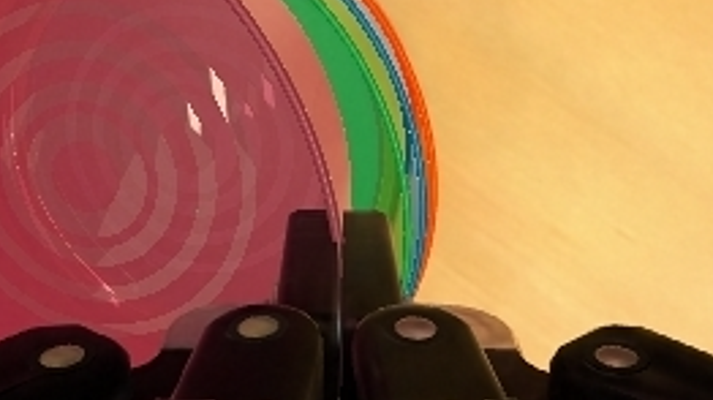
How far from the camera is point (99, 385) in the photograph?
10.0cm

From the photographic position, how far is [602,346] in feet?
0.35

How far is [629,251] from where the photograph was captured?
0.844ft

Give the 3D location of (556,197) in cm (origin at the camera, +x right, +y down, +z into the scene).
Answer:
(4.6, -0.1, 25.7)

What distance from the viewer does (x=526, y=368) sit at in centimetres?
11.4

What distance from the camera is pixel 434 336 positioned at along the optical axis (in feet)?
0.35

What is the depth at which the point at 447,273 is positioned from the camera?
0.27 metres

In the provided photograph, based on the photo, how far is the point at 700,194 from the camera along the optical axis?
0.25 m

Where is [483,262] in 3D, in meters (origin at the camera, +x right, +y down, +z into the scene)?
(0.030, 0.015, 0.266)

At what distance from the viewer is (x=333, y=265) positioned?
0.430 ft

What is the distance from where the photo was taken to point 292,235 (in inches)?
5.54

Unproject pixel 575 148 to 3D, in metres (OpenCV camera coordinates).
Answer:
(0.050, -0.012, 0.252)
